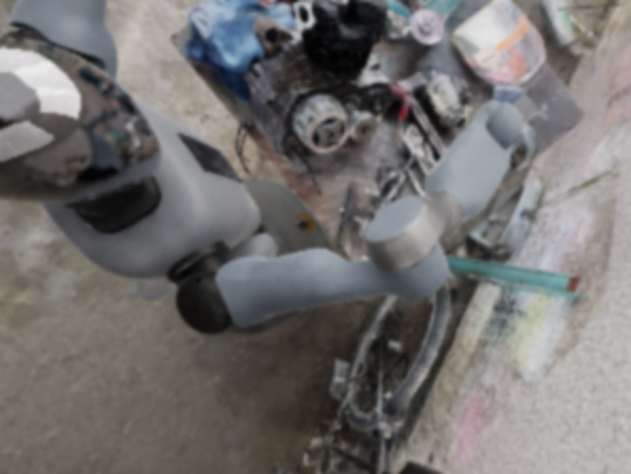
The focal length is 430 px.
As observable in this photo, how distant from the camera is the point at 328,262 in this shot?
0.635 meters

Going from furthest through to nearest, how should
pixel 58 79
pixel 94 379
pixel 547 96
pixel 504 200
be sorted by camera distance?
pixel 94 379, pixel 504 200, pixel 547 96, pixel 58 79

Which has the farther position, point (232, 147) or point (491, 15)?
point (232, 147)

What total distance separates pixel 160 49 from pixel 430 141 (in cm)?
135.4

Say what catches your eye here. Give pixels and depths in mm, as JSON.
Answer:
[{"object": "motorcycle engine", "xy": [330, 71], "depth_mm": 1030}, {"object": "starter motor", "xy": [449, 100], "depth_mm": 1161}, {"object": "angle grinder", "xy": [434, 18], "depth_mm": 1159}, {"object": "rounded package", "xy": [481, 41], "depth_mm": 1193}]

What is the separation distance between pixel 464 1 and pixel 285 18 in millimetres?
497

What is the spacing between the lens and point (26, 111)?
49.1 centimetres

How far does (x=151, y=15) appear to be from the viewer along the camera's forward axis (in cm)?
214.7

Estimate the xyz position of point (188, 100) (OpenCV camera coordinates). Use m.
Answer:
(-0.453, -0.547, 2.116)

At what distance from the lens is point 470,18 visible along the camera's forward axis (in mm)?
1203

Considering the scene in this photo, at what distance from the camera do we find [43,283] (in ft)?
6.929

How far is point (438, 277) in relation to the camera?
0.551 meters

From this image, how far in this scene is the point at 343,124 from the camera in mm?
1057

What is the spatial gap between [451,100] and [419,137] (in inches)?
5.13

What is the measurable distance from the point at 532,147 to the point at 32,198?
1074 mm

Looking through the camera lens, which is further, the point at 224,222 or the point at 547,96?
the point at 547,96

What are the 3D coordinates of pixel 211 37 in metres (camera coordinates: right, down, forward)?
(-0.207, -0.470, 1.224)

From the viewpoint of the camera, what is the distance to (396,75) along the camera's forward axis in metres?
1.253
